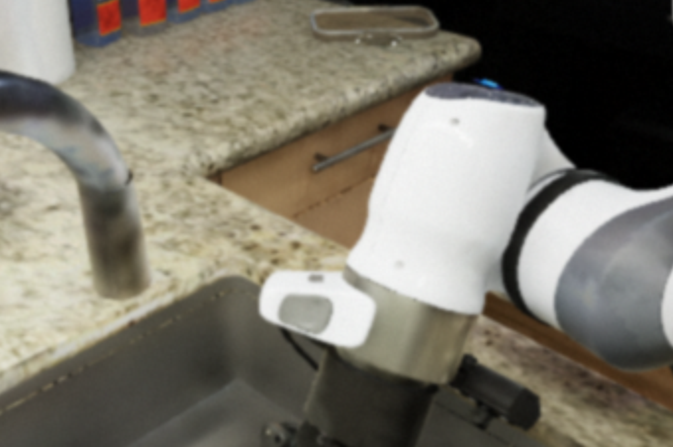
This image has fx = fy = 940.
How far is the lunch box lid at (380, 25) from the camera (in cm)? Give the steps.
Physical size ≈ 19.0 cm
Edges: (310, 25), (439, 25)
Size in pixels = 439 - 310 = 129 px
Distance from the camera = focal length · physical size / size in pixels = 940 · 19.0 / 129 = 138.4 cm
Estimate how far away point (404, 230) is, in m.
0.547
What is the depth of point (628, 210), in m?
0.526
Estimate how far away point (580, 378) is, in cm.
70.4
